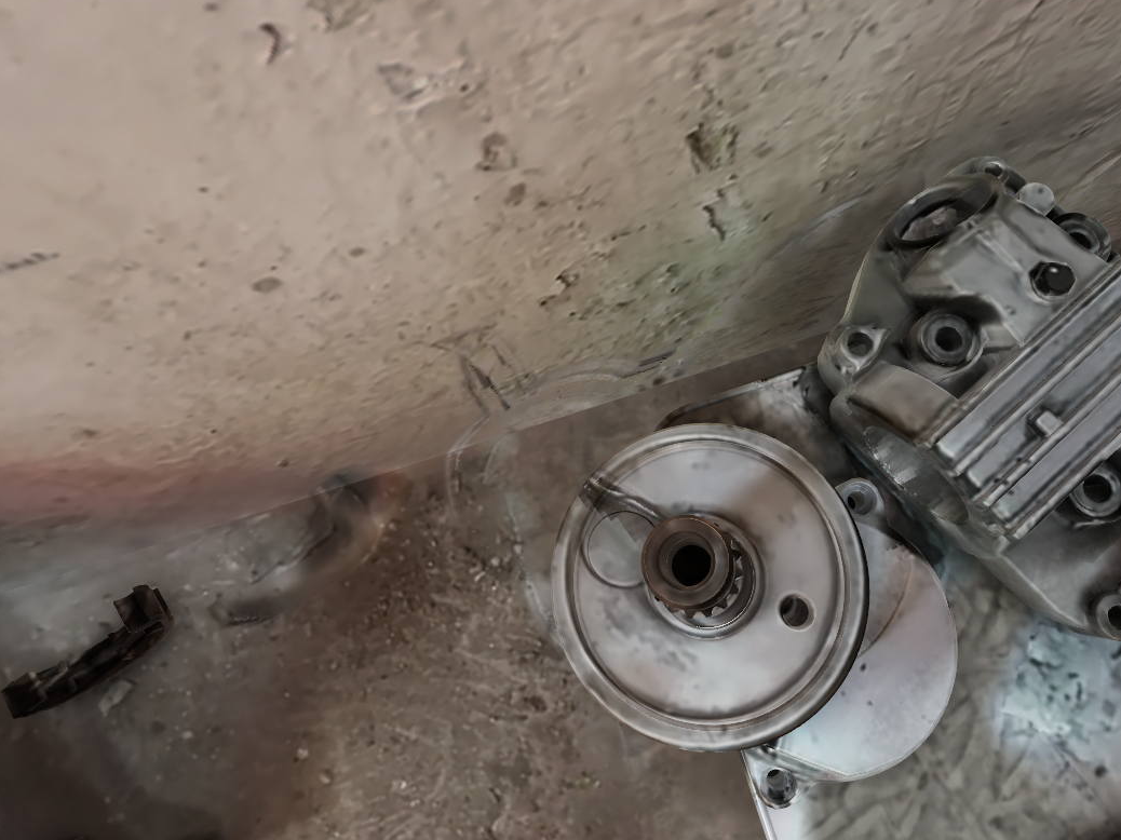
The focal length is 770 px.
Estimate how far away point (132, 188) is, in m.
0.195
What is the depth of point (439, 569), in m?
0.547
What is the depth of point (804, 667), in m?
0.229
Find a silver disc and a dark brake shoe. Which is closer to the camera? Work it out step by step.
Silver disc: at (689, 653), depth ≈ 23.4 cm
Dark brake shoe: at (42, 686), depth ≈ 50.0 cm
Comparison: 23.4 < 50.0
Closer to the camera: silver disc
